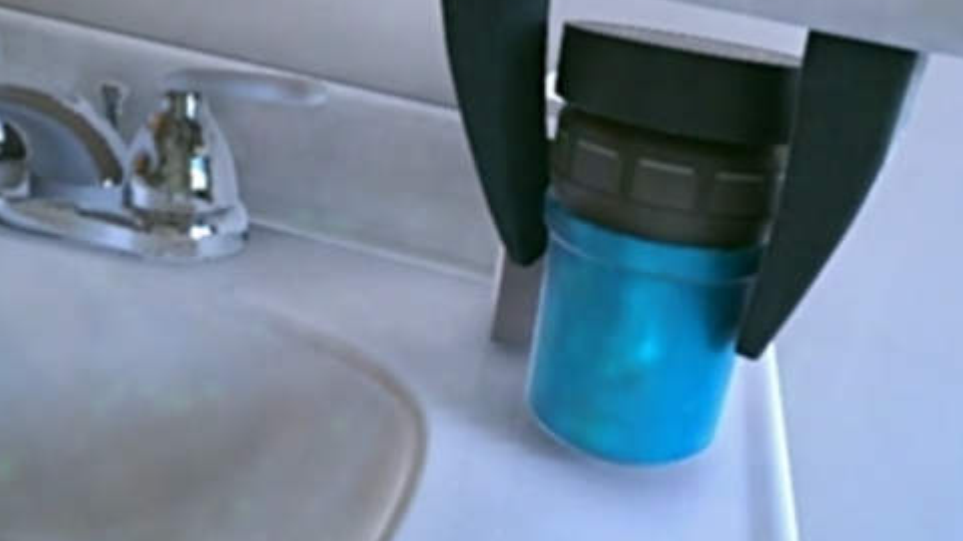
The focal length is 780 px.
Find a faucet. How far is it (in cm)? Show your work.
Position in the image: (43, 111)
Endpoints: (58, 238), (100, 114)
Size in the image = √((100 − 58)² + (238 − 114)²) = 131 px
Physical size ≈ 5.5 cm
Distance from the camera = focal length × physical size ÷ size in the image = 780 × 5.5 ÷ 131 = 32.7 cm
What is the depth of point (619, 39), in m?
0.192
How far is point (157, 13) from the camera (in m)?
0.388
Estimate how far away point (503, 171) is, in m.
0.232
